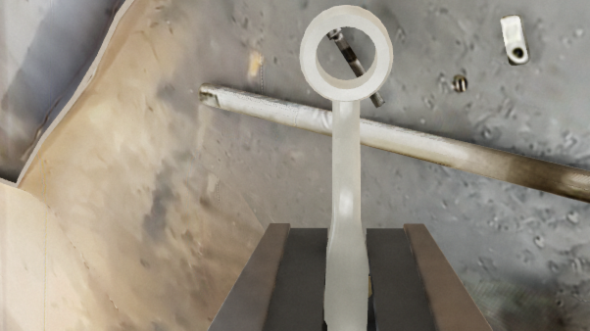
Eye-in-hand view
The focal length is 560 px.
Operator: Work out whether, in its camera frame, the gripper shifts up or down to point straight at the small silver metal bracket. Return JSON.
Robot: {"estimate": "up"}
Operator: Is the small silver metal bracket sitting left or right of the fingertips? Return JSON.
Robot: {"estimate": "right"}
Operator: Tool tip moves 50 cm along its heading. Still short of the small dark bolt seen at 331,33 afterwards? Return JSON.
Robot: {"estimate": false}
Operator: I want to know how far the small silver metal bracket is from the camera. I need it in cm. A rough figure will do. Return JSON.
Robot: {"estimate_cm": 23}
